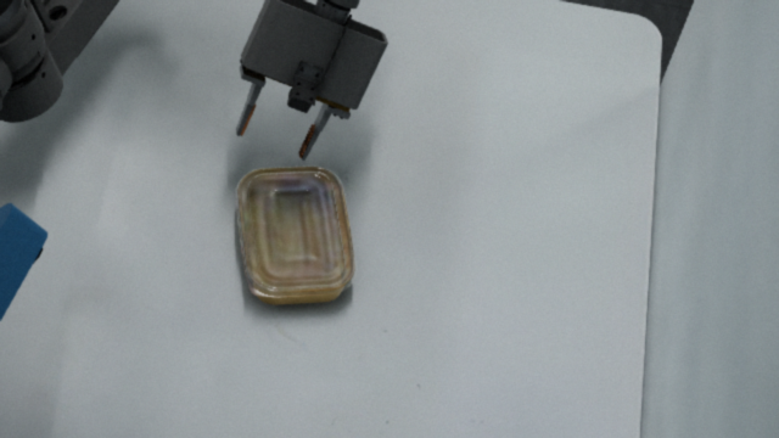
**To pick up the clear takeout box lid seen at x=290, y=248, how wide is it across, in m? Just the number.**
0.13

